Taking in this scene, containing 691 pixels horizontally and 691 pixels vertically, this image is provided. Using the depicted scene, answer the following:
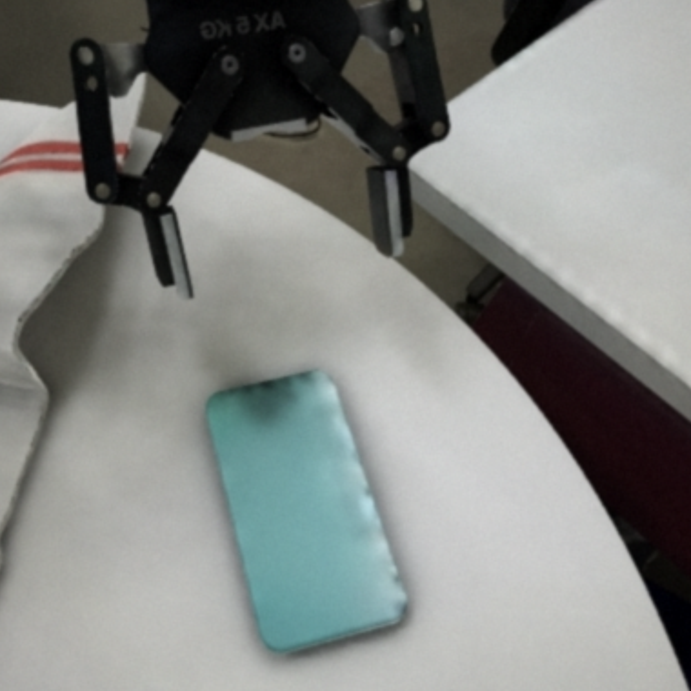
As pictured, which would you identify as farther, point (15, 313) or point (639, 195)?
point (639, 195)

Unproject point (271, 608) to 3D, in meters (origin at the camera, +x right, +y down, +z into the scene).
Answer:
(-0.034, 0.122, 0.342)

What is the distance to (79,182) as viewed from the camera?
0.431 meters

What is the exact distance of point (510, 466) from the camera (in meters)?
0.400

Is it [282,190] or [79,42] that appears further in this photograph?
[282,190]

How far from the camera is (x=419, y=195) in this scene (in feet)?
1.709

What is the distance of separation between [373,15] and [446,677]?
0.940ft

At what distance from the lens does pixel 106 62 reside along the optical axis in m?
0.277

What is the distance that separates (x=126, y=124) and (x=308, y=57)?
0.212m

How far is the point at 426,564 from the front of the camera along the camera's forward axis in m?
0.369

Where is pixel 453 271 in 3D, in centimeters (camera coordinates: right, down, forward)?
(19.8, -13.5, 139.9)

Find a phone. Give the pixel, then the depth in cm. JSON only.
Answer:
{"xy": [331, 584], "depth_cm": 34.9}

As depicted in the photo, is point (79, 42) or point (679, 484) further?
point (679, 484)

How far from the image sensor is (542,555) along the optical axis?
0.376 metres

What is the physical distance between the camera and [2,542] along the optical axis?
36.0 centimetres

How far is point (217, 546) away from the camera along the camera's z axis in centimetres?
36.7

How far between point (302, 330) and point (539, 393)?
0.210 meters

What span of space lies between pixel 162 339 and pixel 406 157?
0.614 ft
